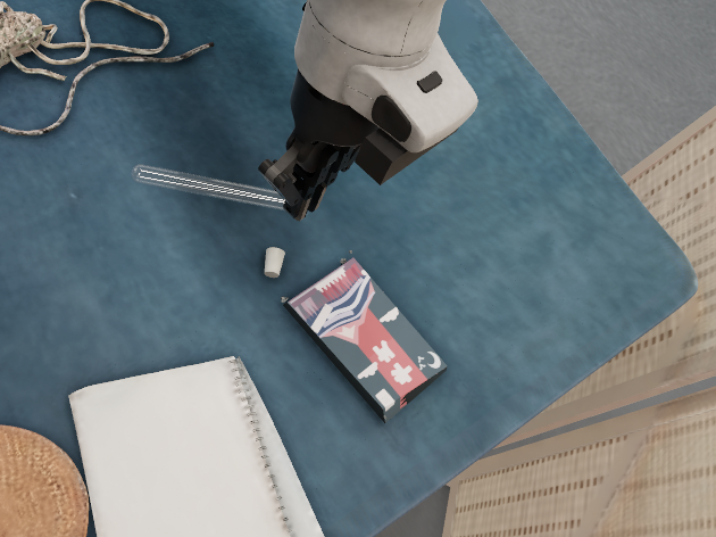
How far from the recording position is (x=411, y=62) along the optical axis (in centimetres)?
43.5

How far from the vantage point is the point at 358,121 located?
47.5 centimetres

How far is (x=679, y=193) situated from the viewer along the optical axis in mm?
1142

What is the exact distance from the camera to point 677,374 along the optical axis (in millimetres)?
952

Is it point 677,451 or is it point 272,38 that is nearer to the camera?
point 272,38

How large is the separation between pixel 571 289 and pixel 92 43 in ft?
2.070

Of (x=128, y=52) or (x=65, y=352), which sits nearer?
(x=65, y=352)

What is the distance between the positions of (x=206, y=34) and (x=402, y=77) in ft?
1.499

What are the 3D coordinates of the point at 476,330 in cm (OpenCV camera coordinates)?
(13.0, 6.9, 75.7)

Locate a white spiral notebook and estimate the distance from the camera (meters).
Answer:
[205,446], 0.569 meters

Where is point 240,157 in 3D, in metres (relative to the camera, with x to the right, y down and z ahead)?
(-0.133, -0.125, 0.739)

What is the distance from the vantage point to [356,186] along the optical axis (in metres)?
0.784

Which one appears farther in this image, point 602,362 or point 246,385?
point 602,362

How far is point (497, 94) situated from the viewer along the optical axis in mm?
952

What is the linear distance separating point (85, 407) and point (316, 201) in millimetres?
272

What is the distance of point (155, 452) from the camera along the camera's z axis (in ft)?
1.803

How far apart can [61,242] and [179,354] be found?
0.157 m

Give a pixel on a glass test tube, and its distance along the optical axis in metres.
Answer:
[239,190], 0.695 metres

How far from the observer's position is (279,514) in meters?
0.577
